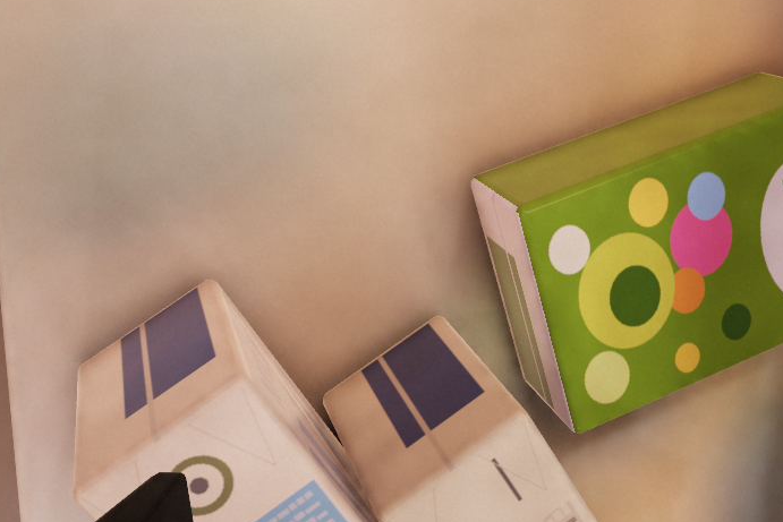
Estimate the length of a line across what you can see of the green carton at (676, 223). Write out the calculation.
Physical size ≈ 7.1 cm
Opposite edges: (637, 115), (729, 367)
Size in pixels = √((729 − 637)² + (367 − 115)²) = 268 px
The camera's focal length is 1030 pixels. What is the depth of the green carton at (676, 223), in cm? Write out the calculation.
Depth = focal length × physical size ÷ size in pixels = 1030 × 7.1 ÷ 268 = 27.3 cm
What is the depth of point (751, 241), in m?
0.264
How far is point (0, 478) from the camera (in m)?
1.028
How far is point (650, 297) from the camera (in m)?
0.258
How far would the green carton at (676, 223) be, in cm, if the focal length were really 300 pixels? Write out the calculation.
Depth = focal length × physical size ÷ size in pixels = 300 × 7.1 ÷ 268 = 7.9 cm
